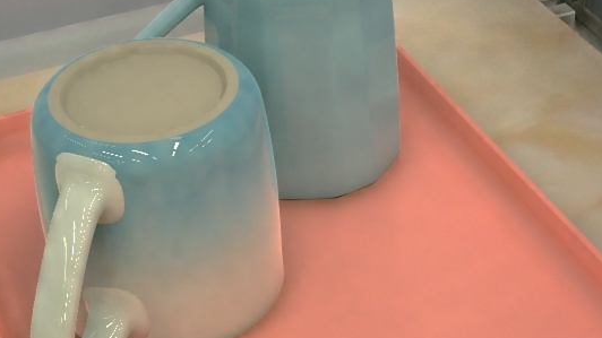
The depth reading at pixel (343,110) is 52.0 cm.
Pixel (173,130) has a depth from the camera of 43.1 cm.
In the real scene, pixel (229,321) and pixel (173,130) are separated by 8.1 cm, point to point.
